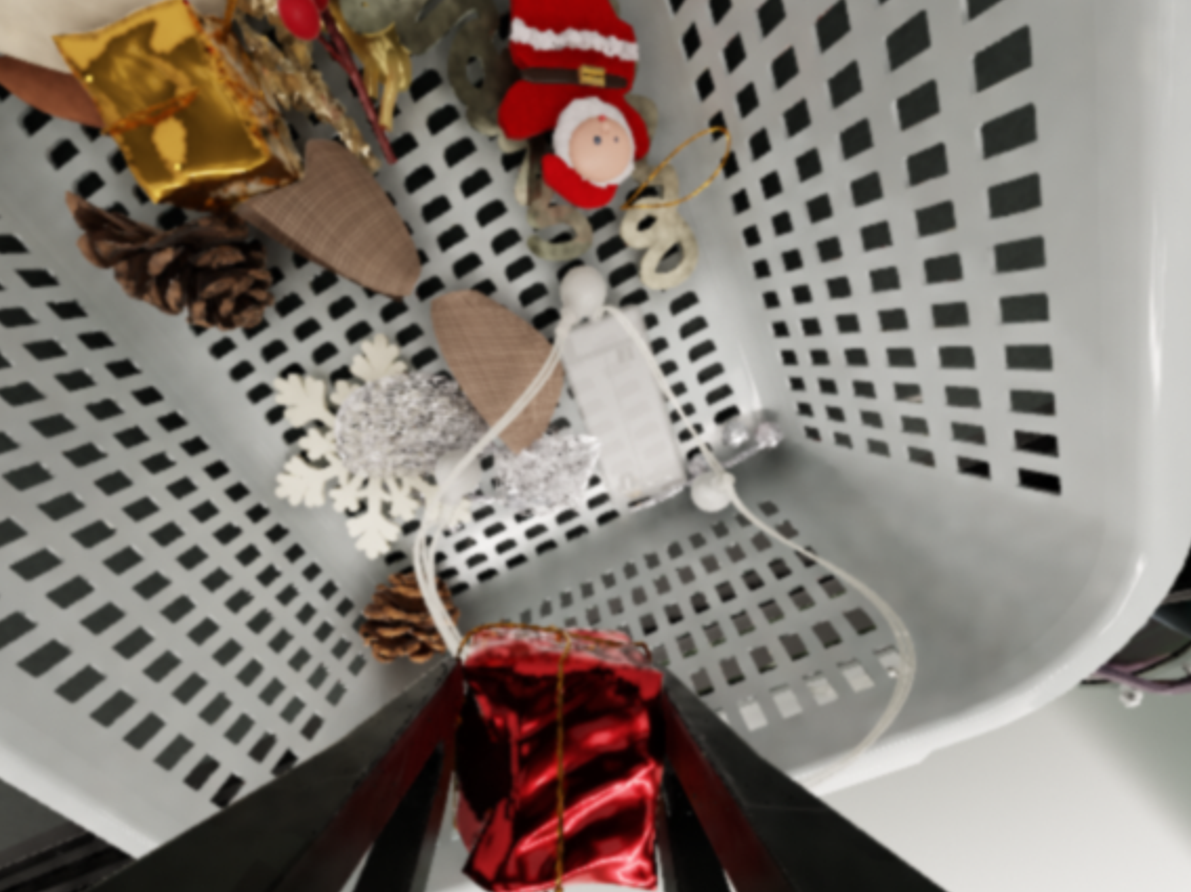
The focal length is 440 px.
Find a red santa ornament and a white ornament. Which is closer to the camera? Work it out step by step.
Red santa ornament: at (576, 49), depth ≈ 12.0 cm
White ornament: at (578, 290), depth ≈ 14.6 cm
Depths: 12.0 < 14.6
Answer: red santa ornament
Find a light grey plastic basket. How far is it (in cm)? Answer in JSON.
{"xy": [1135, 437], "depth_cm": 8.3}
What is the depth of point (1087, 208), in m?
0.072
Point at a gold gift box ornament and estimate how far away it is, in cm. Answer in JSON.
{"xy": [160, 101], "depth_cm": 10.8}
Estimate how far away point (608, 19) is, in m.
0.120
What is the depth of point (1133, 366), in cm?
7.8
